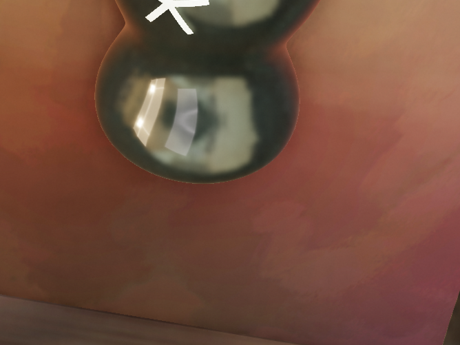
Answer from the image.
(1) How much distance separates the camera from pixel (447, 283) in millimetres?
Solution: 209
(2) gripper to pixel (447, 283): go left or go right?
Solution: right
